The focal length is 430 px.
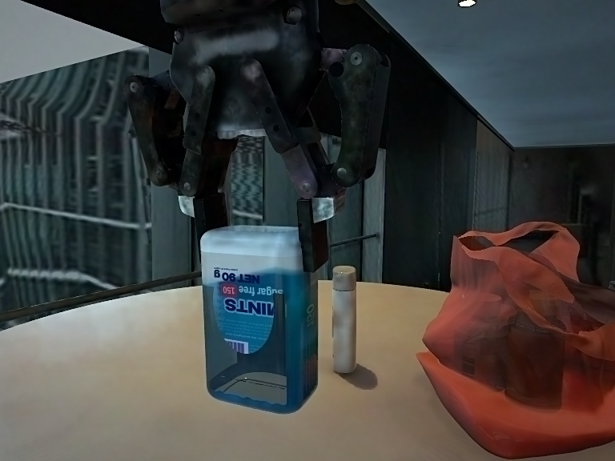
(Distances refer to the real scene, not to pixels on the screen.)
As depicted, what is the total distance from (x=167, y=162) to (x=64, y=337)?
51.9 cm

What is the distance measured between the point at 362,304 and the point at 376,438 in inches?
16.81

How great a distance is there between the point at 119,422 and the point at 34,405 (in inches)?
4.13

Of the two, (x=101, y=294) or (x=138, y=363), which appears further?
(x=101, y=294)

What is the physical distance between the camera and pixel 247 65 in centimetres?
19.6

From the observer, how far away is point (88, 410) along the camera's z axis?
1.387 feet

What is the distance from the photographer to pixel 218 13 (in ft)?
0.618

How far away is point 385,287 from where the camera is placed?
926 millimetres

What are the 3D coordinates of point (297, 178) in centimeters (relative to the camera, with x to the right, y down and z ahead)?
(-0.5, -2.4, 20.5)

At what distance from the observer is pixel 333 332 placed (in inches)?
19.79

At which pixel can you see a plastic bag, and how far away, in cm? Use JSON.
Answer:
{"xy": [554, 376], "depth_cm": 38.6}

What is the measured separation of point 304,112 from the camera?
22.3 centimetres

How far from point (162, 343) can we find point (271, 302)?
0.446 m

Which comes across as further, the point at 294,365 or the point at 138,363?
the point at 138,363

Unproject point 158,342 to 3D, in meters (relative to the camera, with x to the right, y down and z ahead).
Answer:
(-0.210, 0.157, 0.609)

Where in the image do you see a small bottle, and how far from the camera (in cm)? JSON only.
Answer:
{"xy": [344, 365], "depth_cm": 49.8}

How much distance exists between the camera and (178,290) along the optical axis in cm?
91.2

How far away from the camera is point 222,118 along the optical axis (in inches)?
8.49

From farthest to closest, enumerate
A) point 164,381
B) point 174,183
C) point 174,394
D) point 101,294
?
point 101,294, point 164,381, point 174,394, point 174,183
